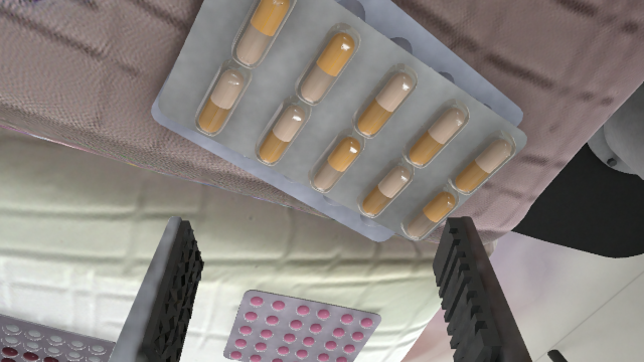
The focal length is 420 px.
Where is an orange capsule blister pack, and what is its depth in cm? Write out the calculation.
Pixel: (358, 118)
Opposite edges: (191, 28), (488, 178)
Apparent size = √((488 - 191)² + (178 - 28)²) = 333 px
Real size ≈ 9.8 cm
Distance from the camera = focal length · real size / apparent size = 420 · 9.8 / 333 = 12.4 cm
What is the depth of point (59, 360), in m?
0.227
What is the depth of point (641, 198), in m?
0.593
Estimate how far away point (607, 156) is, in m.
0.535
